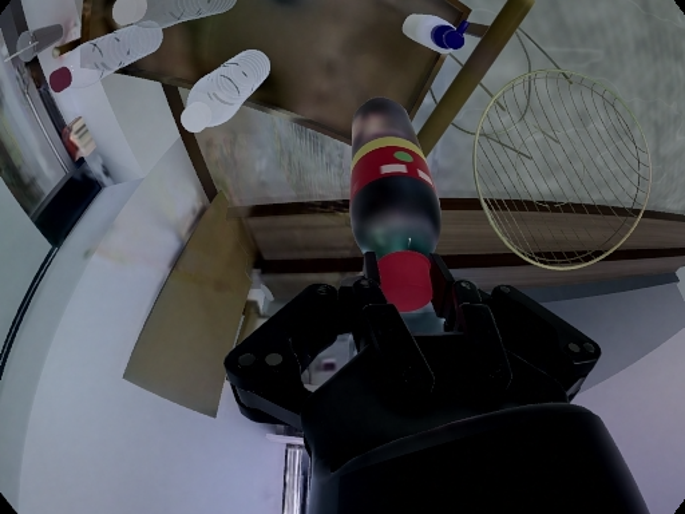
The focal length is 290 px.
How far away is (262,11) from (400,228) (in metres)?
0.417

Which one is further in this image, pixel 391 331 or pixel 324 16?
pixel 324 16

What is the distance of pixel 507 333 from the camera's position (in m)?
0.122

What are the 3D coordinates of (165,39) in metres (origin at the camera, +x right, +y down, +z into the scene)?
(-0.299, -0.367, 0.324)

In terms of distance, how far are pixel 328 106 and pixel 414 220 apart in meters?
0.381

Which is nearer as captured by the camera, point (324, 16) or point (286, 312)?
point (286, 312)

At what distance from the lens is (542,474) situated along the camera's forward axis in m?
0.024

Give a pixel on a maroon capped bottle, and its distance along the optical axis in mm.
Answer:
(86, 66), 193 mm

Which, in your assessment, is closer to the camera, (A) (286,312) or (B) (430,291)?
(A) (286,312)

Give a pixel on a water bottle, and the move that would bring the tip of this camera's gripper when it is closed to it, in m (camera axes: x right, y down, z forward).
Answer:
[224,98], offset (-0.161, -0.176, 0.090)

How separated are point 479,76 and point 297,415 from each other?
1.188ft

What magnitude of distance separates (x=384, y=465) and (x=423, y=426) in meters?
0.030

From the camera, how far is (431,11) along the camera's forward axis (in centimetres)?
30.8

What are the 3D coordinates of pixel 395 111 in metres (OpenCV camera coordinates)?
(0.049, -0.134, 0.240)

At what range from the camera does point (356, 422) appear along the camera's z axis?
6.3 centimetres

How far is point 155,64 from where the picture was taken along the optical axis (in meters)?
0.357

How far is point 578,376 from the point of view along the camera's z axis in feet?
0.247

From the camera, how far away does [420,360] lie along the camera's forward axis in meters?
0.075

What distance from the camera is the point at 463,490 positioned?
27 mm

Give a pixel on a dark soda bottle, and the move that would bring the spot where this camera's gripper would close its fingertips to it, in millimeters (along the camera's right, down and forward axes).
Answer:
(410, 198), offset (4, -39, -9)
